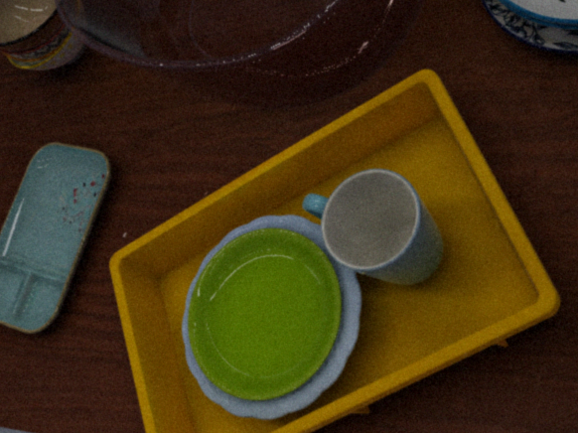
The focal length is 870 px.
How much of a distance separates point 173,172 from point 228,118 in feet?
0.281

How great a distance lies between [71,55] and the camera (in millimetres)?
1043

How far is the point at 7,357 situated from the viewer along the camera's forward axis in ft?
3.205

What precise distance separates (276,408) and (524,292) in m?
0.230

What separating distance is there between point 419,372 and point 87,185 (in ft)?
1.590

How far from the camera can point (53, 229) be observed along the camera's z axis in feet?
3.269

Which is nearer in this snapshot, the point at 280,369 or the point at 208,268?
the point at 280,369

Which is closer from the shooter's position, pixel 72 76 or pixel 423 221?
pixel 423 221

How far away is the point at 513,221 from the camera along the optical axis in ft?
2.229

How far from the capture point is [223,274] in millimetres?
829

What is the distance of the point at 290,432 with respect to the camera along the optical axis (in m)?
0.713

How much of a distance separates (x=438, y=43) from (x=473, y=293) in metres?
0.254

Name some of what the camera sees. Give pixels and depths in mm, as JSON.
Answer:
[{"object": "light blue mug", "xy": [383, 239], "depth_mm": 780}, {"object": "green plate", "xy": [282, 297], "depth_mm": 796}]

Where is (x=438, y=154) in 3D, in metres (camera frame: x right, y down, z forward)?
(0.137, -0.057, 0.796)

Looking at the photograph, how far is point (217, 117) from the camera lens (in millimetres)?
943

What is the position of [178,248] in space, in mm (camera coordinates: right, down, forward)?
(-112, 32, 872)

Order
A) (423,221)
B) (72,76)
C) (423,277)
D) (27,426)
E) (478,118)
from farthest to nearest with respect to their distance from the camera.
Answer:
(72,76) > (27,426) > (478,118) > (423,277) > (423,221)

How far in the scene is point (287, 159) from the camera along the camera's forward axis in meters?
0.803
